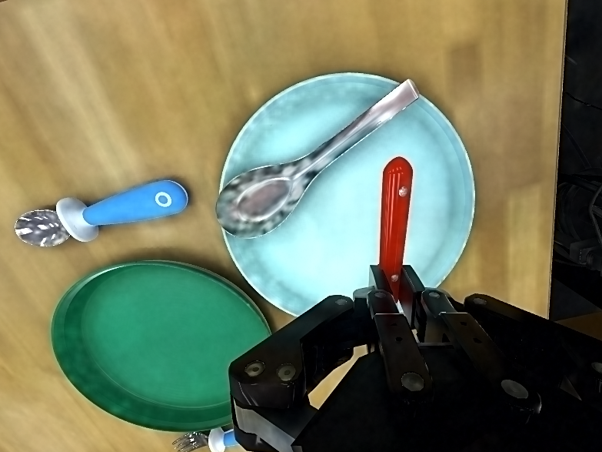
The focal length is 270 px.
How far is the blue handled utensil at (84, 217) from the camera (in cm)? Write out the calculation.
Real size ≈ 13.4 cm
Edges: (14, 230), (187, 199)
Size in pixels = √((187 − 14)² + (230 − 199)²) = 176 px
Depth = focal length × real size ÷ size in pixels = 270 × 13.4 ÷ 176 = 20.6 cm
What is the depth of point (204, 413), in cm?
28.3
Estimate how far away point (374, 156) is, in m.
0.204
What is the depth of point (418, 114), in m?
0.190
